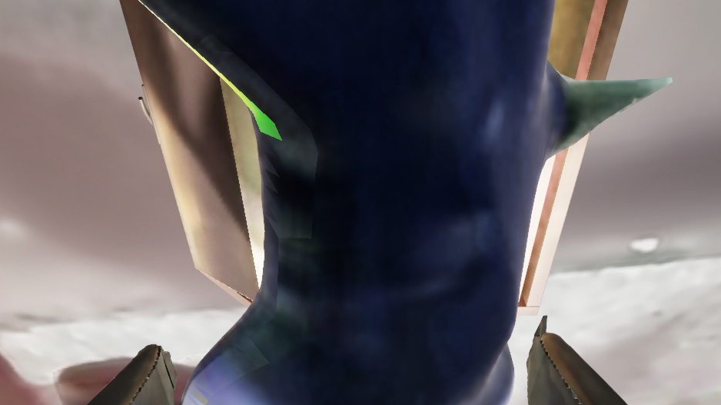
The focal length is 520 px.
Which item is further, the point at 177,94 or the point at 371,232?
the point at 177,94

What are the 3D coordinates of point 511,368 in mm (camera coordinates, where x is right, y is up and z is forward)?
(26, -28, 88)

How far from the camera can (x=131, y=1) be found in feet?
0.36

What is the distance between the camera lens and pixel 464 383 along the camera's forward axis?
7.1 cm

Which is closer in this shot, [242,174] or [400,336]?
[400,336]

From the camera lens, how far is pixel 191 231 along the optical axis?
148 millimetres

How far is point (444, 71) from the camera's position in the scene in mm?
39

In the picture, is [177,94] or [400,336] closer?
[400,336]

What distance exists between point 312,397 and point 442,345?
0.067 feet

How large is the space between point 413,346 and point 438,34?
40 mm

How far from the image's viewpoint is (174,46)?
0.11m

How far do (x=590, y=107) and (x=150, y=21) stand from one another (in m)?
0.09

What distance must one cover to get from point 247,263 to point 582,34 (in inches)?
3.79

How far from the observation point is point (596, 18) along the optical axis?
0.329ft

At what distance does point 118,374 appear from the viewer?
0.09m

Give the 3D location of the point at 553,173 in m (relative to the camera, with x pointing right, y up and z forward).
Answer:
(0.046, 0.007, 0.124)

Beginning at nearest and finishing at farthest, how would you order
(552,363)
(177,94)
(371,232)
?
(371,232) < (552,363) < (177,94)

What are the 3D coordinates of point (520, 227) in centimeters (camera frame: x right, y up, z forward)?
(1.8, -0.3, 5.8)

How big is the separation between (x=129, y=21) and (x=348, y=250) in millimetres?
90

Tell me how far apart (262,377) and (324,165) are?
41 mm

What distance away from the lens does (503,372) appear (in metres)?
0.09

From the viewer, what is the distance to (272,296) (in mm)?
67

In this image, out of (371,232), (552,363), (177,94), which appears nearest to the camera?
(371,232)
